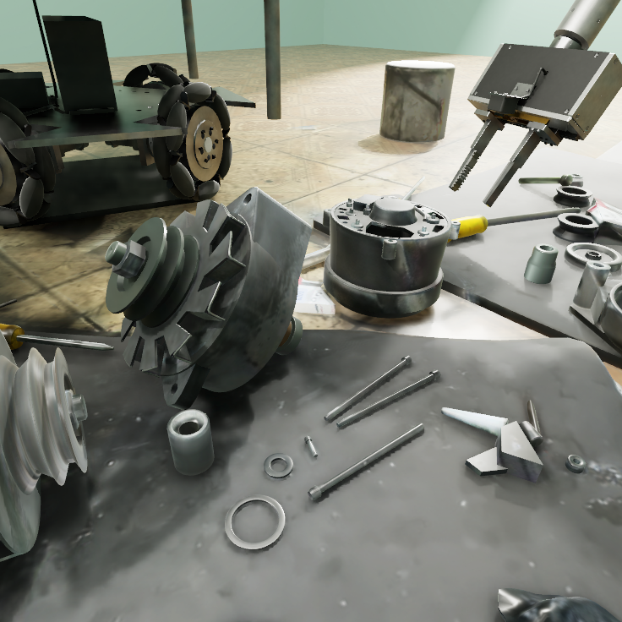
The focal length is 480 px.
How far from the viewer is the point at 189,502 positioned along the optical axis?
0.991 feet

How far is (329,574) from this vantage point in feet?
0.871

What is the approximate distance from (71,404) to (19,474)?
43mm

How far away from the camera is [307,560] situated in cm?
27.2

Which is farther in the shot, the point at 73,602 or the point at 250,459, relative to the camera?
the point at 250,459

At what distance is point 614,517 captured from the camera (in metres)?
0.297

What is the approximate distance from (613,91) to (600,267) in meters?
0.210

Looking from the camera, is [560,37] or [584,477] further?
[560,37]

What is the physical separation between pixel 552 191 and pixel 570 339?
1.570 feet

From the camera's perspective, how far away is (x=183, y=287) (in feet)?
1.064

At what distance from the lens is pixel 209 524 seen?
290 millimetres

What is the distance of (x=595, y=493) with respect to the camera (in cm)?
31.1

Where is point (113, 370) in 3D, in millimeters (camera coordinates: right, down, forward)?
(-169, 51, 409)

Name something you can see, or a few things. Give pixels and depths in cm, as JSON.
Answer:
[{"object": "metal cooling fan", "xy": [215, 270], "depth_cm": 31.6}, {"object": "grey angular block", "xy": [518, 437], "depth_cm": 32.7}, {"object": "white parts packet", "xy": [616, 226], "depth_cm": 62.1}, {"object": "black alternator housing", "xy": [367, 258], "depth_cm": 45.0}, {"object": "dark pulley", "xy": [179, 252], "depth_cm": 32.0}, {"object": "mottled grey-brown cylinder", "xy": [408, 104], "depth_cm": 110.3}]

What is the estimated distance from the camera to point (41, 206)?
2.145ft

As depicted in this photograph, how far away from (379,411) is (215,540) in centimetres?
15.2

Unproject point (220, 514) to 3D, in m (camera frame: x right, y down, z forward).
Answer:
(-0.056, 0.125, 0.296)

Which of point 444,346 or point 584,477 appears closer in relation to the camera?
point 584,477
